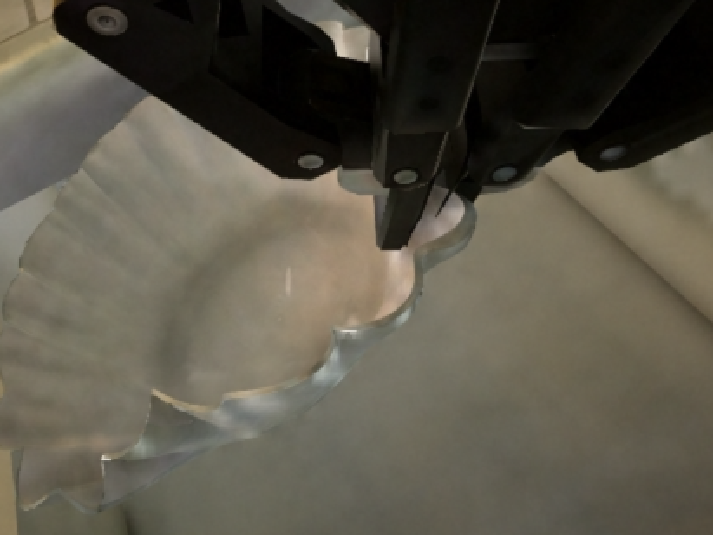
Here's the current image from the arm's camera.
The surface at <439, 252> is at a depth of 0.138 m.
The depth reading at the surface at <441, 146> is 0.118 m.
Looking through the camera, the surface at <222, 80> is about 0.097 m away.
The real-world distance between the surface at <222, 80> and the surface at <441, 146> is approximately 0.041 m.
